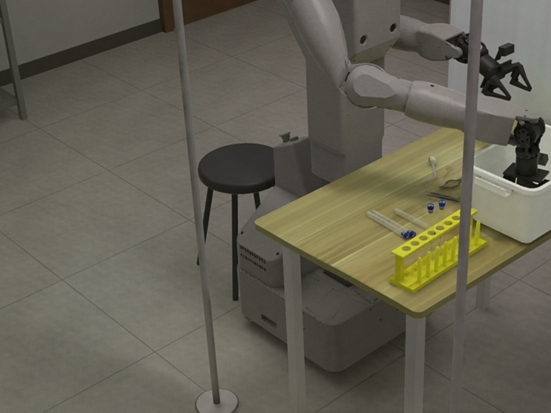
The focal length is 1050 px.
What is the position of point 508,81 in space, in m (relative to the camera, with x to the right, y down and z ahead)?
(0.740, -0.397, 3.329)

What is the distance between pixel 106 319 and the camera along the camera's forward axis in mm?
3730

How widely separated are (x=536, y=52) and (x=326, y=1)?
0.82 metres

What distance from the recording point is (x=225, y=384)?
11.138ft

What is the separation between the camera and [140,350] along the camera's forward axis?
3.57 m

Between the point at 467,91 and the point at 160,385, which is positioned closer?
the point at 467,91

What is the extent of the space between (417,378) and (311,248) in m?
0.43

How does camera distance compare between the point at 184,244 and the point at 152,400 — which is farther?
the point at 184,244

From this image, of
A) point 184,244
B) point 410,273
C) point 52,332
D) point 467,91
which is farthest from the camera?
point 184,244

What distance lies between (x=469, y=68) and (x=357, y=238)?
0.88 m

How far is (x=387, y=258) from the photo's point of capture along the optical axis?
265.5cm

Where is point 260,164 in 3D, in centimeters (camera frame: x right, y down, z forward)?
(-5.3, -14.8, 369.9)

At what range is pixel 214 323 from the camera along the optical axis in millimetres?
3676

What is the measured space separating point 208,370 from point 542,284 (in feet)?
4.13

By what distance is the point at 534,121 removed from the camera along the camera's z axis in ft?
8.69

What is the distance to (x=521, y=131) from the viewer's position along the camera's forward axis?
2.65m

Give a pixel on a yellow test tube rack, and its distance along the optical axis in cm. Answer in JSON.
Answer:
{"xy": [414, 272], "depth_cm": 257.7}

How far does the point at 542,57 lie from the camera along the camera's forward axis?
3.19m
